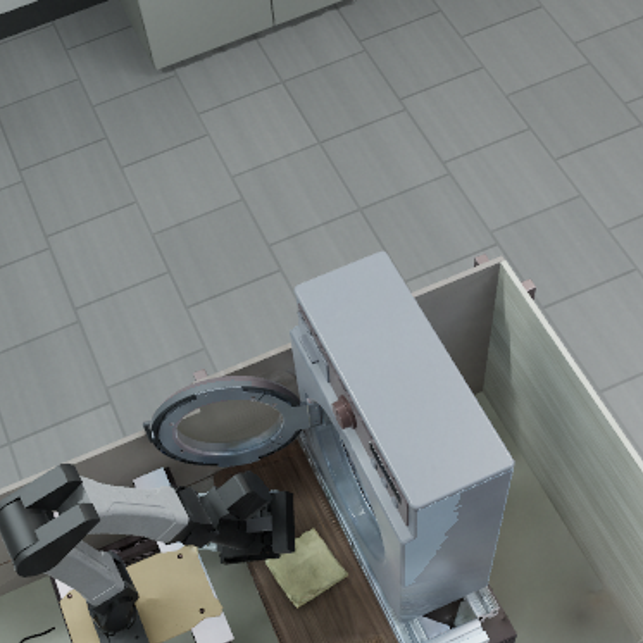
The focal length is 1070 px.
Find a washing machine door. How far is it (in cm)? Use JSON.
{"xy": [226, 412], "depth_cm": 166.1}
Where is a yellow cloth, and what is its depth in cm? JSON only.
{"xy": [312, 576], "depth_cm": 178.2}
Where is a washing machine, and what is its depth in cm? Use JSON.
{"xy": [387, 354], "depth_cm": 142.3}
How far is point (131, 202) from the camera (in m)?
3.367
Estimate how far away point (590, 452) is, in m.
1.672
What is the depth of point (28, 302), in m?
3.216
